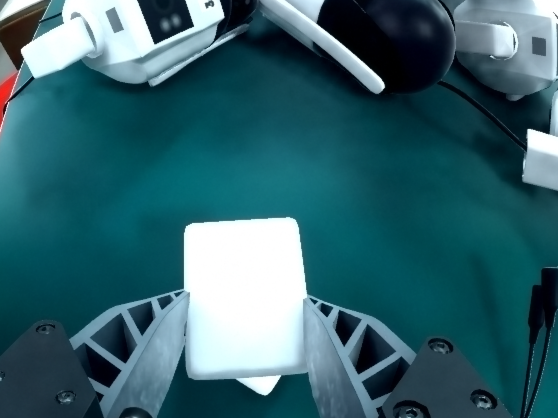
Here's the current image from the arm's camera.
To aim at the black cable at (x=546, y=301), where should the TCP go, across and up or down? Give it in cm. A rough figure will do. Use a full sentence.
Depth aside, aligning with the black cable at (x=546, y=301) needs a move of 18 cm to the right and 2 cm down.
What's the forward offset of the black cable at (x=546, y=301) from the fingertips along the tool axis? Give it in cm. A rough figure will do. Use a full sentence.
The along-axis distance from the fingertips to the black cable at (x=546, y=301) works out to 1 cm.
